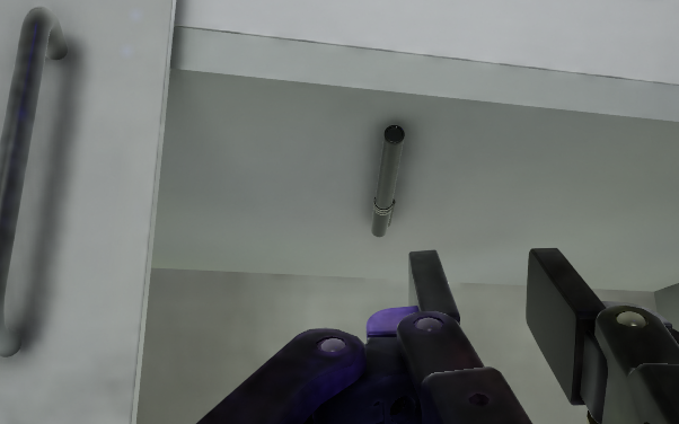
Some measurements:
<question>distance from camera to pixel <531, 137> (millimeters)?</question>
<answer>approximately 312 mm</answer>
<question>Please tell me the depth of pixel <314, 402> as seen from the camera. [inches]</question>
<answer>approximately 4.2 in</answer>
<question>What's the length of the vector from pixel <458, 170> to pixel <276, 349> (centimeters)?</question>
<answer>approximately 25.1 cm</answer>
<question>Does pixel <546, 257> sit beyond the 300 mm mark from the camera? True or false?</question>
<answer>false</answer>
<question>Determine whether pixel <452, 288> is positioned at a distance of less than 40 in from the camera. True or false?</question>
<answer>true</answer>
